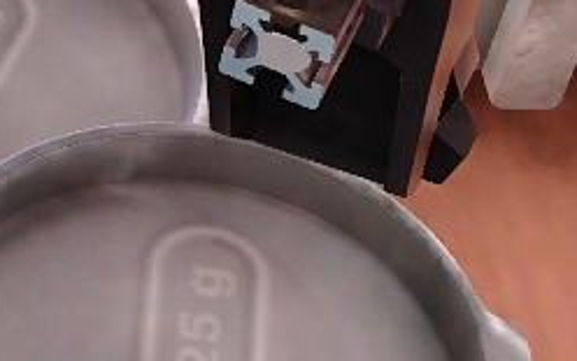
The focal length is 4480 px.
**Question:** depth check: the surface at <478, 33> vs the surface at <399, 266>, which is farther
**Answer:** surface at <478, 33>

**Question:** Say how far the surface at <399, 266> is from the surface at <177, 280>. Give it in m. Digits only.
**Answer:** 0.025

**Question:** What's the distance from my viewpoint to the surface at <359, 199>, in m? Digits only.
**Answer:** 0.497

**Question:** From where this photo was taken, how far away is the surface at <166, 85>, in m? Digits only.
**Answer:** 0.546

